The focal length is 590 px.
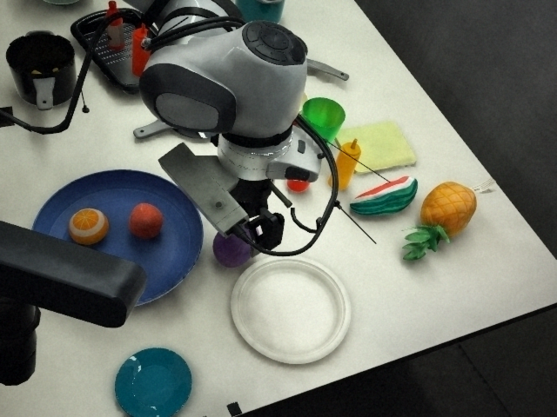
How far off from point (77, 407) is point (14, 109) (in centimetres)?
56.8

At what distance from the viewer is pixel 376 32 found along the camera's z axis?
1.355m

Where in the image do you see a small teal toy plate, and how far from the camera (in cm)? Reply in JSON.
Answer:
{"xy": [155, 373], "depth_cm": 78.9}

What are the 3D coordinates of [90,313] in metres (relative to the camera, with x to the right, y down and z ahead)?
(-0.119, 0.066, 0.373)

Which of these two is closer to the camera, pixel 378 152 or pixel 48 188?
pixel 48 188

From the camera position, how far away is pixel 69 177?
0.974m

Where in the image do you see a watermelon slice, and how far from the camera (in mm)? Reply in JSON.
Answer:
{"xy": [392, 197], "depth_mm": 987}

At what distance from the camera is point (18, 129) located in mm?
1023

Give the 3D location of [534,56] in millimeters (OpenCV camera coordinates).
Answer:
(542, -321, 1245)

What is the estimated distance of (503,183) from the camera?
139.4cm

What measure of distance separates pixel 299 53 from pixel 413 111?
641 millimetres

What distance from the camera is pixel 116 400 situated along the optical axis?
762 millimetres

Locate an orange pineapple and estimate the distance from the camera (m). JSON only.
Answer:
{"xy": [439, 223], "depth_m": 0.963}

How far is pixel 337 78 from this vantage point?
1.232 meters

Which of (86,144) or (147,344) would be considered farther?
(86,144)

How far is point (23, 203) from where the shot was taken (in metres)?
0.930

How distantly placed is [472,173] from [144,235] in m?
0.622

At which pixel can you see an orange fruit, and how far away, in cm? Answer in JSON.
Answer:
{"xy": [86, 227], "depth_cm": 86.9}

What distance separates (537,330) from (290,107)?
110.8cm

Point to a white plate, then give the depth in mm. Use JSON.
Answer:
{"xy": [285, 294], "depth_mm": 893}

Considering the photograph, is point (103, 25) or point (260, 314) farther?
point (260, 314)

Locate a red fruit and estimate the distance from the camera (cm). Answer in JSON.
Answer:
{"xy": [145, 214], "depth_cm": 88.2}

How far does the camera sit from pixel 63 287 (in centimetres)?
36.4
